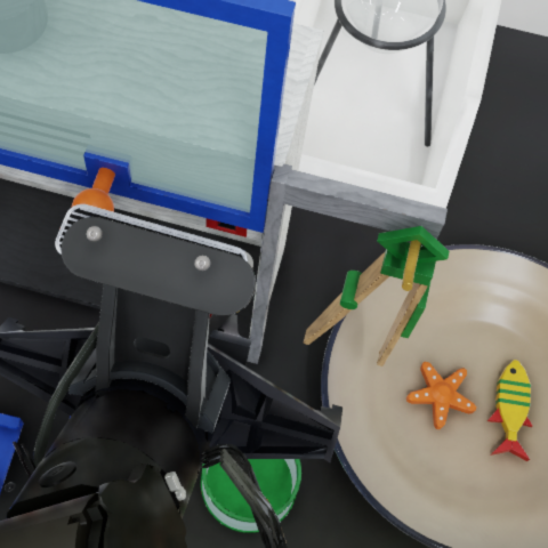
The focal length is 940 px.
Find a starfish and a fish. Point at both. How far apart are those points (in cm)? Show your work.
Starfish: pixel (437, 395), depth ≈ 65.6 cm
Fish: pixel (508, 404), depth ≈ 65.6 cm
Difference across the image ≈ 4.9 cm
Depth difference = 65.6 − 65.6 = 0.0 cm
Distance = √(difference across the image² + depth difference²) = √(4.9² + 0.0²) = 4.9 cm
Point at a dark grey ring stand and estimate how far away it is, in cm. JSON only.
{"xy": [345, 23], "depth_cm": 67.4}
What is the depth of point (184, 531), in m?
0.334
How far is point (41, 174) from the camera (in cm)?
52.1
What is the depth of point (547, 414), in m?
0.663
